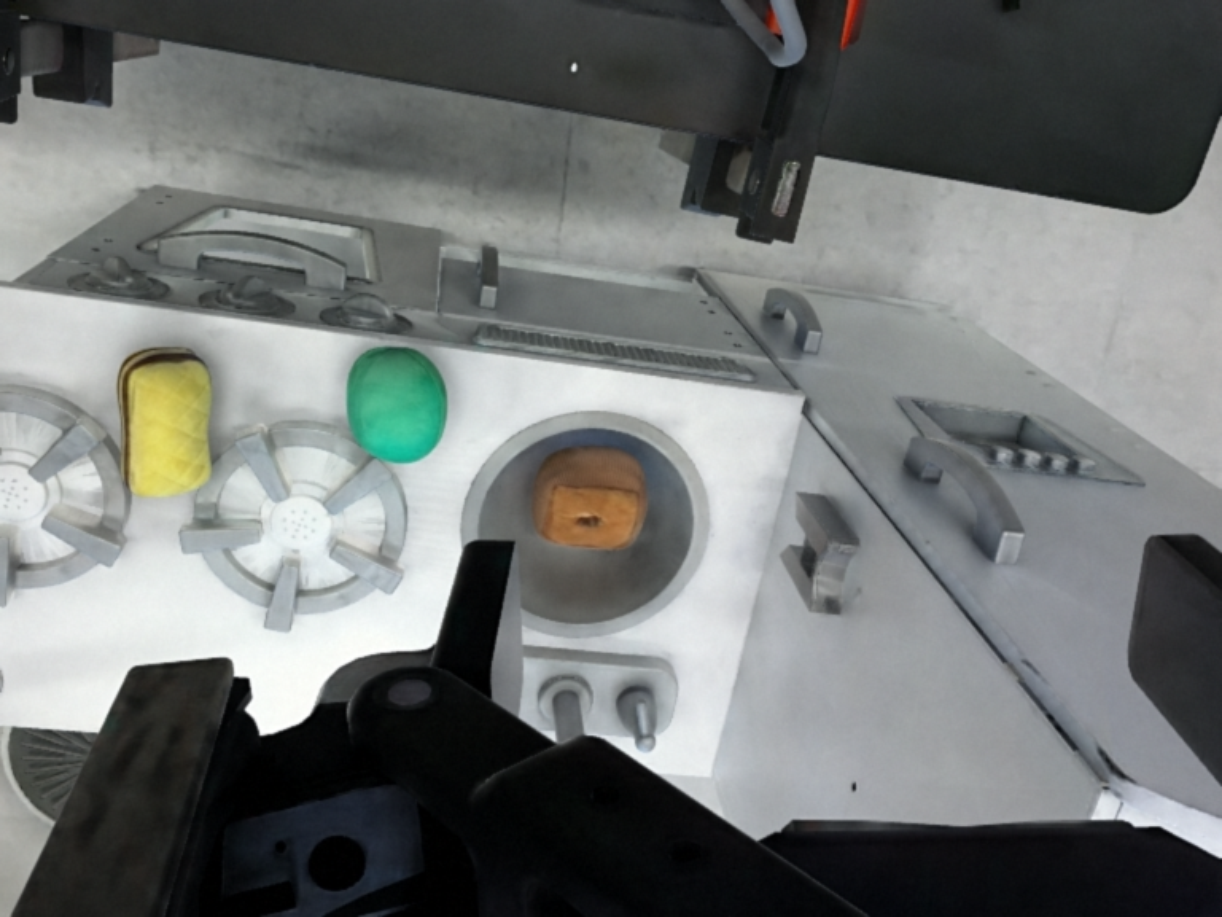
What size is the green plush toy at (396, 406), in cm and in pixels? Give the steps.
Actual size ≈ 6.8 cm
Opposite edges: (396, 347), (396, 463)
Size in the image = 463 - 347 = 116 px
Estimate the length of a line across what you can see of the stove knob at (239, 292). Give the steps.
Actual size ≈ 3.3 cm
Opposite edges: (218, 292), (272, 292)
Size in the image = 272 - 218 = 54 px
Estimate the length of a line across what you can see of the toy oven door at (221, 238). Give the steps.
Actual size ≈ 25.1 cm
Opposite edges: (98, 221), (438, 269)
Size in the image = √((438 - 98)² + (269 - 221)²) = 343 px
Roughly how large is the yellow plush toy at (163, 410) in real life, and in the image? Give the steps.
Actual size ≈ 8.7 cm
Opposite edges: (163, 347), (163, 496)
Size in the image = 496 - 347 = 149 px
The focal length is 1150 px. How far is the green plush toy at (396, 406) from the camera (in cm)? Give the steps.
Distance = focal length × actual size / size in the image = 1150 × 6.8 / 116 = 67.4 cm
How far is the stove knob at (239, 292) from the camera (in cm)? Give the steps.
Distance = focal length × actual size / size in the image = 1150 × 3.3 / 54 = 70.3 cm
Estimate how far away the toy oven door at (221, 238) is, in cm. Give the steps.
Distance = focal length × actual size / size in the image = 1150 × 25.1 / 343 = 84.2 cm
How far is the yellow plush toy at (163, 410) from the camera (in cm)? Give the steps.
Distance = focal length × actual size / size in the image = 1150 × 8.7 / 149 = 67.1 cm
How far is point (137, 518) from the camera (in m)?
0.721
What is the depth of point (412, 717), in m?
0.109
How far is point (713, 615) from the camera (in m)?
0.801
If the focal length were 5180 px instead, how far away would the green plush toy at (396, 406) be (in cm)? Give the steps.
Distance = focal length × actual size / size in the image = 5180 × 6.8 / 116 = 303.7 cm
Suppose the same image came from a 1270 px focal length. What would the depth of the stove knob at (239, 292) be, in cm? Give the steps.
Distance = focal length × actual size / size in the image = 1270 × 3.3 / 54 = 77.6 cm
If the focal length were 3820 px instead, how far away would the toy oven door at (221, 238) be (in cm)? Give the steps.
Distance = focal length × actual size / size in the image = 3820 × 25.1 / 343 = 279.5 cm
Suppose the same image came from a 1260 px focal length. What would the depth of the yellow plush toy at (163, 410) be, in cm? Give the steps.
Distance = focal length × actual size / size in the image = 1260 × 8.7 / 149 = 73.6 cm
